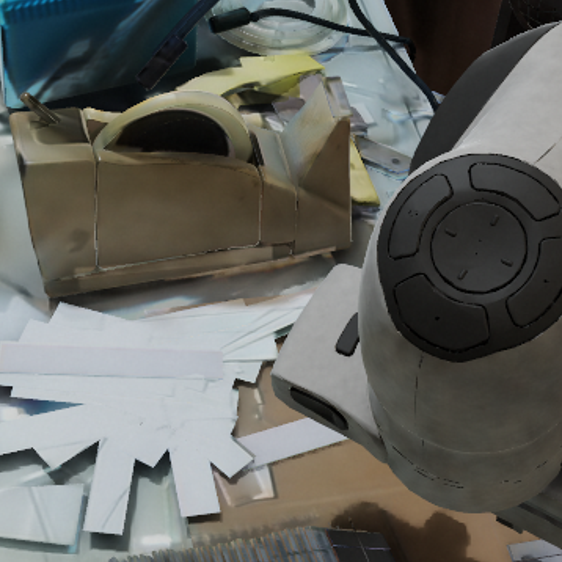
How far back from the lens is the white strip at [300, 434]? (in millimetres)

784 mm or so.

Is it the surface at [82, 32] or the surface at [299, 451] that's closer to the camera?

It's the surface at [299, 451].

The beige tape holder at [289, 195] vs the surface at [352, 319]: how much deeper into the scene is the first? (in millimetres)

Approximately 231 mm.

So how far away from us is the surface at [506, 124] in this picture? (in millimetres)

I'd estimate 500 mm.

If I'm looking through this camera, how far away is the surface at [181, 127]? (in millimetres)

Around 809 mm.

